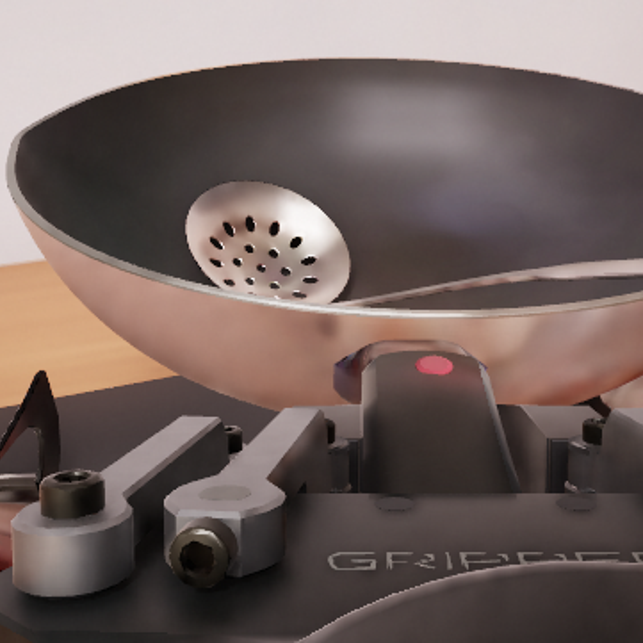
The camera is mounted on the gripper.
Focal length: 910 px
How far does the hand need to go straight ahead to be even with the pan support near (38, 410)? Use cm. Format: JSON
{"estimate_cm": 21.6}
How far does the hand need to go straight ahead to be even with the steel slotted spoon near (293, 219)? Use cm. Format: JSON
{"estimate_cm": 23.1}
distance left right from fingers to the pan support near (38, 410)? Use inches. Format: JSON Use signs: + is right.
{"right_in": -6.5}
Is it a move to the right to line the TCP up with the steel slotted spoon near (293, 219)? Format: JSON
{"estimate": false}
